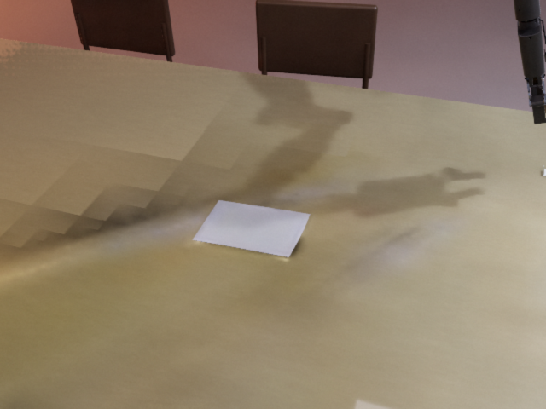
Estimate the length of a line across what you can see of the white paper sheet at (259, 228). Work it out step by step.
Actual size ~ 21.2 cm
Edges: (206, 219), (300, 235)
Size in pixels = sqrt((300 - 206)**2 + (235 - 219)**2) = 95 px
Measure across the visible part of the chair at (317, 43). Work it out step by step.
Actual size ~ 41.7 cm
Edges: (256, 40), (374, 46)
Size in pixels = sqrt((374 - 256)**2 + (46 - 40)**2) = 118 px
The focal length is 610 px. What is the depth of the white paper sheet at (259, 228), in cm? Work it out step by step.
Depth = focal length * actual size / size in pixels = 610 * 21.2 / 95 = 136.1 cm
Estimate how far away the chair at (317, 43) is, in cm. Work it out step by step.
Depth = focal length * actual size / size in pixels = 610 * 41.7 / 118 = 215.6 cm
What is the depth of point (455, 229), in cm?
128.3
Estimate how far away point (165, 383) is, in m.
1.01
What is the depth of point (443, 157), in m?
1.49
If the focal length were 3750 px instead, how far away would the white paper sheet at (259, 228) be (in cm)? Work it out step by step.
Depth = focal length * actual size / size in pixels = 3750 * 21.2 / 95 = 836.8 cm
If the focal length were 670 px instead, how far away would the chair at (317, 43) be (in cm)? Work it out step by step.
Depth = focal length * actual size / size in pixels = 670 * 41.7 / 118 = 236.8 cm
